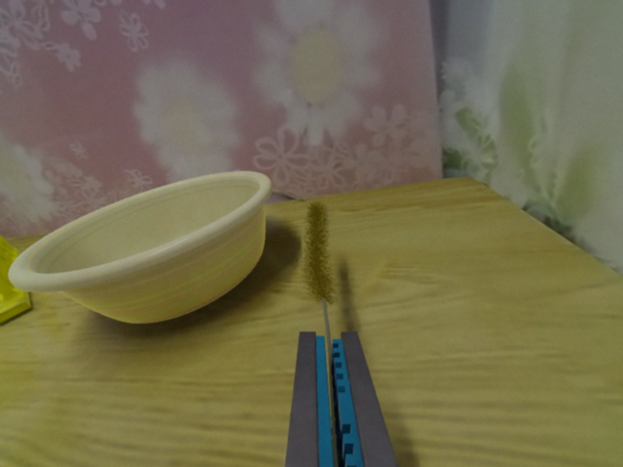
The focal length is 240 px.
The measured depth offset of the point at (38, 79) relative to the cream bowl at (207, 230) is 7.8 inches.
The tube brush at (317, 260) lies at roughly 5.7 inches from the camera.
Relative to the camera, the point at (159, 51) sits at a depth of 13.5 inches.
